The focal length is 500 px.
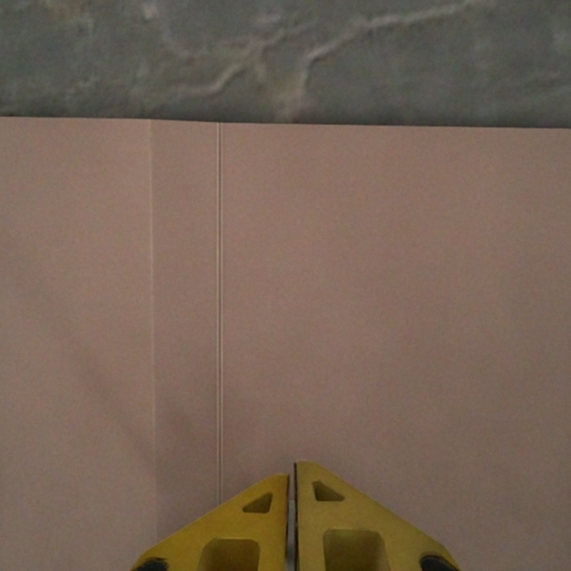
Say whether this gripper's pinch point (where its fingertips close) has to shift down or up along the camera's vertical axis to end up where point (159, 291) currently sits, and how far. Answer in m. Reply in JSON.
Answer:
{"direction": "up", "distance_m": 0.041}

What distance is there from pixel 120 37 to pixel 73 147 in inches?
1.61

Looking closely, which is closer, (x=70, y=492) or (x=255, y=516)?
(x=255, y=516)

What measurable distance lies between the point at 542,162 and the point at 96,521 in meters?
0.159

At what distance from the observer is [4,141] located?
130 mm

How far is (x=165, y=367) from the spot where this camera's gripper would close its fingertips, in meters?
0.046

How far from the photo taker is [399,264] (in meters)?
0.138

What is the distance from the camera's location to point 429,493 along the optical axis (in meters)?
0.142

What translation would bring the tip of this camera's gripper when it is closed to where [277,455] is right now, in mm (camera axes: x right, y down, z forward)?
(-3, 6, 28)

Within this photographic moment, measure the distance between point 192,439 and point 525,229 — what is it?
11.0 cm

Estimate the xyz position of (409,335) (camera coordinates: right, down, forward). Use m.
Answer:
(0.035, 0.014, 0.139)

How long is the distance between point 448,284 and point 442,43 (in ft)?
0.233

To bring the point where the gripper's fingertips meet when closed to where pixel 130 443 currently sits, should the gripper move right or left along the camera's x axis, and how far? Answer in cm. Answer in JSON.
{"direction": "left", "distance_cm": 4.4}

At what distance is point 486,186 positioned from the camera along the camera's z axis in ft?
0.451

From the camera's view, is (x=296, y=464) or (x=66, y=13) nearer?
(x=296, y=464)

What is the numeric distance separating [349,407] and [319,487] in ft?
0.139

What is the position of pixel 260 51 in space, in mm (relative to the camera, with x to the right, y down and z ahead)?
(-7, -69, 146)

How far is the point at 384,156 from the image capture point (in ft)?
0.446

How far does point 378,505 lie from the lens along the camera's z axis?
3.60 inches

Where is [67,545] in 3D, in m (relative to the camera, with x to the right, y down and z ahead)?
(-0.061, 0.073, 0.140)

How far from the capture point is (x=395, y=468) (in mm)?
142

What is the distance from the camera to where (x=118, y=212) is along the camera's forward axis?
132 millimetres

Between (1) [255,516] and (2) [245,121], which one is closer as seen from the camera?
(1) [255,516]

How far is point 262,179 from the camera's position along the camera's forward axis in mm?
135

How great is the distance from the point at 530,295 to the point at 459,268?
2.2 cm
